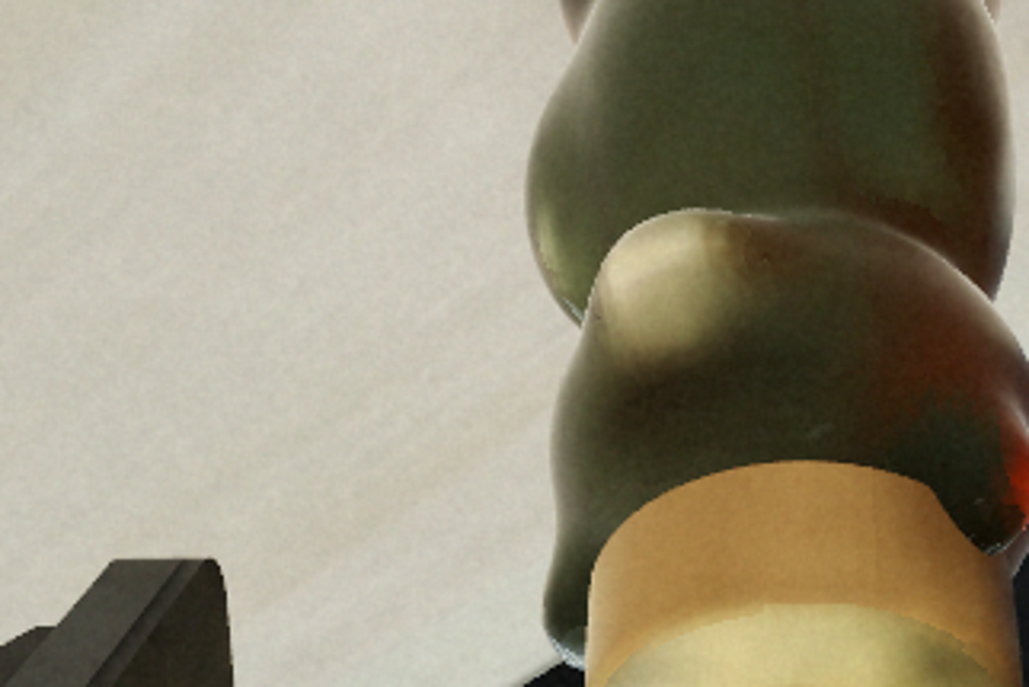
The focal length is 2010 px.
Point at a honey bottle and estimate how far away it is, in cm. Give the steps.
Position in the image: (691, 161)
Edges: (524, 209), (1015, 190)
Apparent size = √((1015 - 524)² + (209 - 190)²) = 491 px
Actual size ≈ 5.6 cm
Depth = focal length · actual size / apparent size = 2010 · 5.6 / 491 = 22.9 cm
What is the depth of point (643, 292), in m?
0.191
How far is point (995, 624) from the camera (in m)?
0.180
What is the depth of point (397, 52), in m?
0.303
